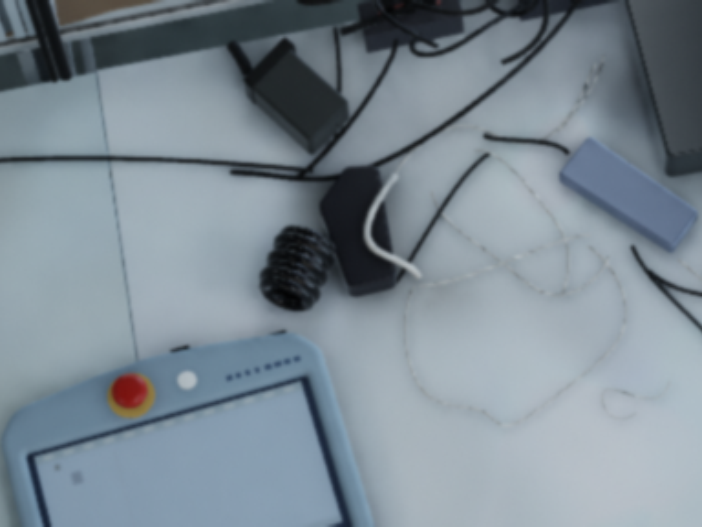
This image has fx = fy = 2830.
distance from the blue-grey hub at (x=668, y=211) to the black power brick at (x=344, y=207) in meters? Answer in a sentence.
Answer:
The distance from the blue-grey hub at (x=668, y=211) to the black power brick at (x=344, y=207) is 0.3 m.
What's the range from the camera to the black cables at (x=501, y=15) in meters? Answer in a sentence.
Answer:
Relative to the camera, the black cables at (x=501, y=15) sit at a depth of 2.6 m.
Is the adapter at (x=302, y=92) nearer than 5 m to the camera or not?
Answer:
Yep.
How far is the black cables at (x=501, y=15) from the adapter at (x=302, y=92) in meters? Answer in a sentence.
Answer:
The segment joining the black cables at (x=501, y=15) and the adapter at (x=302, y=92) has a length of 0.2 m.
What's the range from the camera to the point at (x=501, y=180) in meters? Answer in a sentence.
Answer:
The distance between the camera and the point at (x=501, y=180) comes out to 2.7 m.
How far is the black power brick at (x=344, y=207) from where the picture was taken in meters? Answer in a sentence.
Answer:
The distance between the lens and the black power brick at (x=344, y=207) is 2.6 m.
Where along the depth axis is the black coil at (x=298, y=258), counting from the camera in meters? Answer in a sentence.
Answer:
In this image, the depth of the black coil at (x=298, y=258) is roughly 2.6 m.
